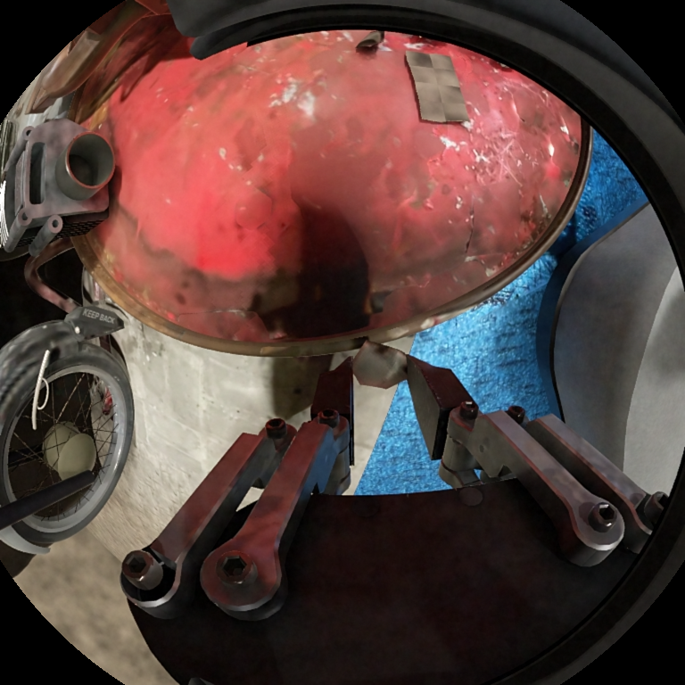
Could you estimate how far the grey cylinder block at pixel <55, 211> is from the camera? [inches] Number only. 4.6
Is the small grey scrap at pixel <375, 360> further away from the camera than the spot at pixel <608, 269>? No.
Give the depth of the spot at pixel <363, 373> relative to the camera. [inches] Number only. 5.1
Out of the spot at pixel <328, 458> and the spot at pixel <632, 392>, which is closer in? spot at pixel <328, 458>
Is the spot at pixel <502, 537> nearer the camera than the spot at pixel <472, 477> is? Yes.
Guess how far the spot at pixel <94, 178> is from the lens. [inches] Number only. 6.1
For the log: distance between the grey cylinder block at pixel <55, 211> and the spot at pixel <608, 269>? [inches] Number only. 21.5
